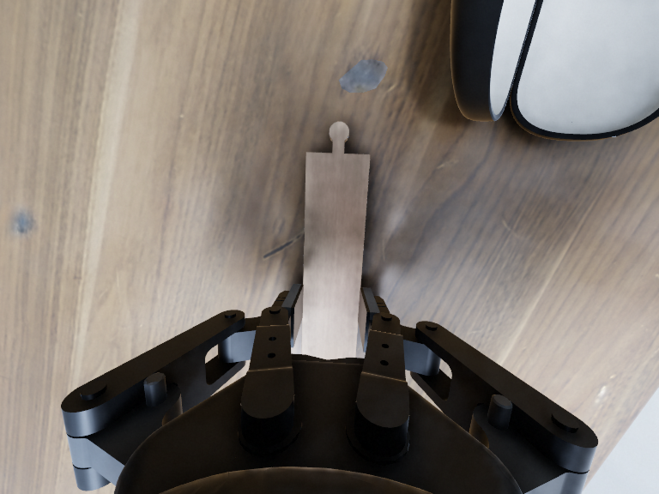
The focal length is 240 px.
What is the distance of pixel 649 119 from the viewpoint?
110 mm

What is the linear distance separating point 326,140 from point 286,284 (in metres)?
0.093

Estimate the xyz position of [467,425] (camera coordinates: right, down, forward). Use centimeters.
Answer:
(4.6, 6.0, 8.2)

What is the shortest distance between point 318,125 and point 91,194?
14.9 cm

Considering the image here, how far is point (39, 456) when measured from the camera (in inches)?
7.73

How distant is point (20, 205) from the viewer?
15.7 centimetres

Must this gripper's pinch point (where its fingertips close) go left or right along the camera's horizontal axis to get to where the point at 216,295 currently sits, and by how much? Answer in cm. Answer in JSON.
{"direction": "left", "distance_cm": 7.7}

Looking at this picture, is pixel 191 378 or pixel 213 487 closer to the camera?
pixel 213 487

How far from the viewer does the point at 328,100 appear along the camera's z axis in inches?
5.49

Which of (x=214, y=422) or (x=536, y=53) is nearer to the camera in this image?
(x=214, y=422)

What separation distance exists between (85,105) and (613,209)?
32.0 centimetres

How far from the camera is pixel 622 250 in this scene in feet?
0.495

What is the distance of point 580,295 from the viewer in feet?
0.516

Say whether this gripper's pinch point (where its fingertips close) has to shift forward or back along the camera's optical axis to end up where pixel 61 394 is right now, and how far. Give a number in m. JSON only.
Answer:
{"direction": "forward", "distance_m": 0.032}

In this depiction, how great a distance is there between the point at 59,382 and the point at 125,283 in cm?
10.0

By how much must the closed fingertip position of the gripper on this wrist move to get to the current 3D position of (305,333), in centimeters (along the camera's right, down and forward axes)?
(-1.7, 2.0, 0.6)

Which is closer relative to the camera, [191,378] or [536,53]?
[191,378]

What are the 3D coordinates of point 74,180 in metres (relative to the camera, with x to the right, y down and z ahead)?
(-0.159, -0.041, 0.152)

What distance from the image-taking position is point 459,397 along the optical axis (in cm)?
8.5

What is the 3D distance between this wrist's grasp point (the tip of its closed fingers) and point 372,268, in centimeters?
3.5

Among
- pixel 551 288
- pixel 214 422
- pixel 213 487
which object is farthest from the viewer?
pixel 551 288

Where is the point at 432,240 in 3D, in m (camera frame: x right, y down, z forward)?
(0.064, -0.004, 0.153)

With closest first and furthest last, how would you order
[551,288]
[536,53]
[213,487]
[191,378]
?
[213,487]
[191,378]
[536,53]
[551,288]

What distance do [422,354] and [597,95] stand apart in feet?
0.507

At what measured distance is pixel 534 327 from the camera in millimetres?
162

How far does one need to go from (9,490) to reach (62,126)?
302 millimetres

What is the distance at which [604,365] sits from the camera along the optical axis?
16.6cm
